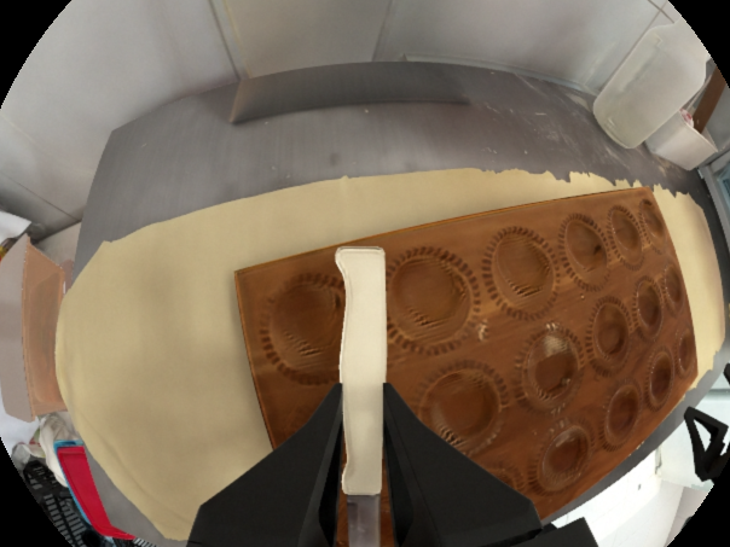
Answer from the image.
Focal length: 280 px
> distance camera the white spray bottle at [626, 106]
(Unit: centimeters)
17.1 cm
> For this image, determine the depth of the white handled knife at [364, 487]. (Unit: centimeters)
8.9 cm
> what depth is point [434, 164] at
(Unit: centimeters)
19.7 cm
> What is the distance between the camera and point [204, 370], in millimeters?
156 mm
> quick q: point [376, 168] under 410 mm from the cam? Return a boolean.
True
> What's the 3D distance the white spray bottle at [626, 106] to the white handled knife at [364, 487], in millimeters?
408 mm
